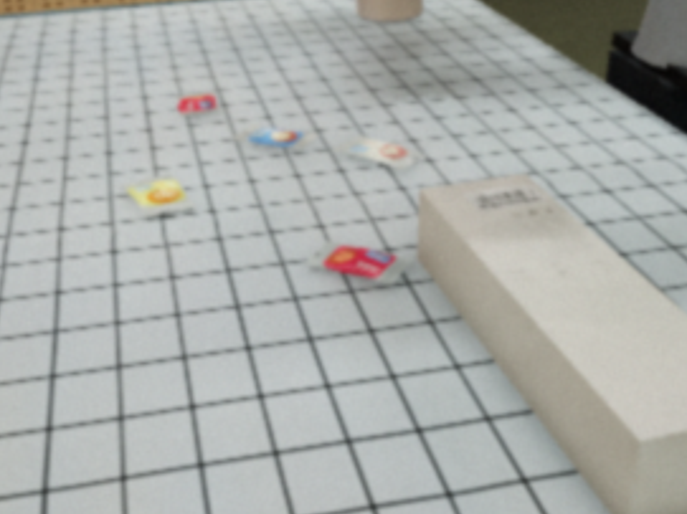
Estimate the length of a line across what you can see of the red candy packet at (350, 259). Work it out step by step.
Physical span ≈ 6.3 cm
Edges: (317, 252), (402, 272)
Span in pixels = √((402 - 317)² + (272 - 252)²) = 87 px
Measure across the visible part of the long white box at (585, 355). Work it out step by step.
Physical span ≈ 9.5 cm
Edges: (535, 414), (648, 283)
Span in pixels = √((648 - 535)² + (414 - 283)²) = 173 px
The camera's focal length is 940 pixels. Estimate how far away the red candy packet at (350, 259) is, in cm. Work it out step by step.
Depth = focal length × physical span / span in pixels = 940 × 6.3 / 87 = 68.1 cm
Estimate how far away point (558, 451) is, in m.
0.474
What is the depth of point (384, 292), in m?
0.616
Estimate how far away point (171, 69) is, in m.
1.058
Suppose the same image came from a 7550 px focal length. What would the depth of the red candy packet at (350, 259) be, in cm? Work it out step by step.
Depth = focal length × physical span / span in pixels = 7550 × 6.3 / 87 = 546.7 cm
